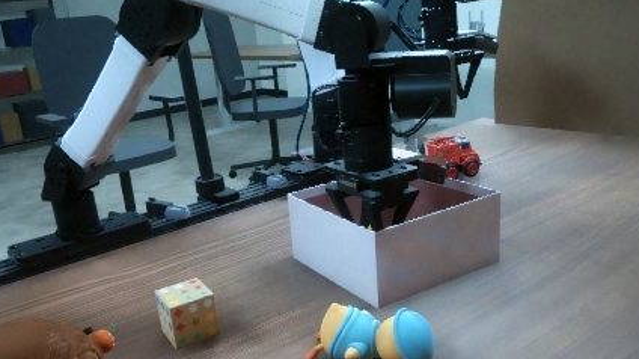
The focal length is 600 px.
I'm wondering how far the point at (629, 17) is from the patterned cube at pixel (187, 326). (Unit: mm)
1076

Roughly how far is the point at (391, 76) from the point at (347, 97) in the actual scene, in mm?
52

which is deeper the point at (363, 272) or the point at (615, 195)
point at (615, 195)

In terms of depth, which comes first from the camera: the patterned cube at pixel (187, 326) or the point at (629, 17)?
patterned cube at pixel (187, 326)

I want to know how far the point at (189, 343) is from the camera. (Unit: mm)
618

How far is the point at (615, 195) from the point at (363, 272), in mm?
501

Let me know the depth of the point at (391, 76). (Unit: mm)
652

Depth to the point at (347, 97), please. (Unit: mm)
667

